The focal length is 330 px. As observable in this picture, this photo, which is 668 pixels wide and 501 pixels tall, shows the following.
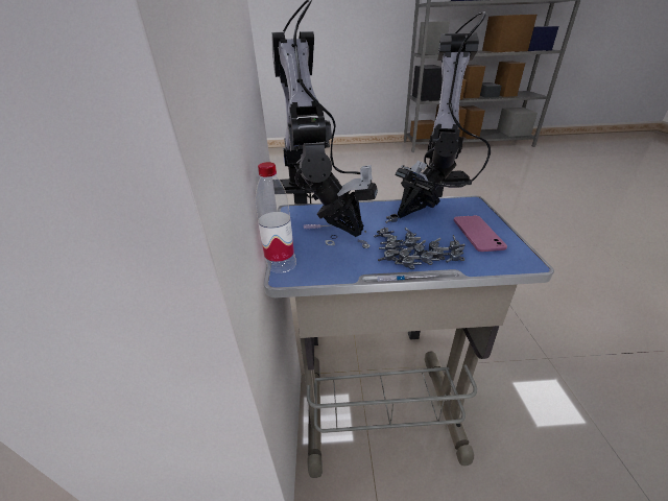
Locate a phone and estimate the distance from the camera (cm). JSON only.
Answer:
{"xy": [471, 227], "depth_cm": 82.6}

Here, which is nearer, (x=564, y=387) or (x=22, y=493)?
(x=22, y=493)

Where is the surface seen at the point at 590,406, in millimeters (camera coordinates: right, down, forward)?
(958, 584, 1239)

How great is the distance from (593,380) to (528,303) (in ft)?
1.481

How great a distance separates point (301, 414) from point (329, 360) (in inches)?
10.36

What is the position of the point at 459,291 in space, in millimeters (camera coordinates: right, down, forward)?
(277, 91, 730)

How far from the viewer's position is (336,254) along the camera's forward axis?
2.500 feet

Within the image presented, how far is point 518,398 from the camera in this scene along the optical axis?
50.18 inches

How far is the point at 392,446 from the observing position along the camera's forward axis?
3.747 ft

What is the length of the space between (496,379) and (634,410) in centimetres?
46.9

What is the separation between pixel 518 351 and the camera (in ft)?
4.777

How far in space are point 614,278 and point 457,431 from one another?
4.720ft

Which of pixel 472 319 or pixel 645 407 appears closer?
pixel 472 319

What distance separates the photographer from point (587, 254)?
2.042 meters

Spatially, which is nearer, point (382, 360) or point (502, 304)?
point (502, 304)

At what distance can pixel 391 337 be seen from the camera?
1539mm

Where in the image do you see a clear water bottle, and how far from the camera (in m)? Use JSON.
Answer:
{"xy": [280, 253], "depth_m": 0.671}

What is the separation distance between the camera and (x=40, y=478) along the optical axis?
1089mm

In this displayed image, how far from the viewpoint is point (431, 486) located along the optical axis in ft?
3.406
